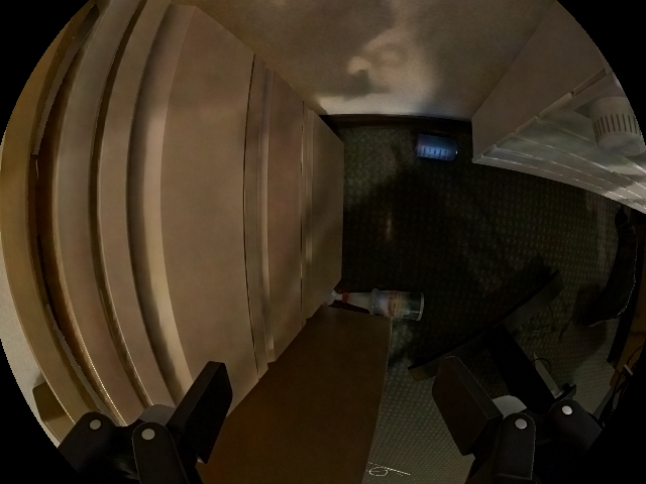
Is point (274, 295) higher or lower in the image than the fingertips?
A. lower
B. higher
B.
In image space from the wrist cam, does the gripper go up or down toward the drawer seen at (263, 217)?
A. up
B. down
A.
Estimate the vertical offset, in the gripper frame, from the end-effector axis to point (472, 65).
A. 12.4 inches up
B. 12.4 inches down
A.
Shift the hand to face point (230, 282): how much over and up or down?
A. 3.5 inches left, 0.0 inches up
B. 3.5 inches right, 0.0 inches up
A.
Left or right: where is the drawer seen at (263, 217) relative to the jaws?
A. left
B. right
A.
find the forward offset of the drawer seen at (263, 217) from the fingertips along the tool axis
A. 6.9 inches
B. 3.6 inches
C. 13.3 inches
A.
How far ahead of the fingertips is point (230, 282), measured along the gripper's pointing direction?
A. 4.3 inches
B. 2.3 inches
A.
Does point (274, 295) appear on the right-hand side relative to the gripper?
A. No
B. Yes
A.
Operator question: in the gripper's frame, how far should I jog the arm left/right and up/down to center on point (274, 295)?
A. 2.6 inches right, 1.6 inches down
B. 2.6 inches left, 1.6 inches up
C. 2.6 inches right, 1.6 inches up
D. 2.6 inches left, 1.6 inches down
D.
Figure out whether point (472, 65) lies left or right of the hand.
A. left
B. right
B.
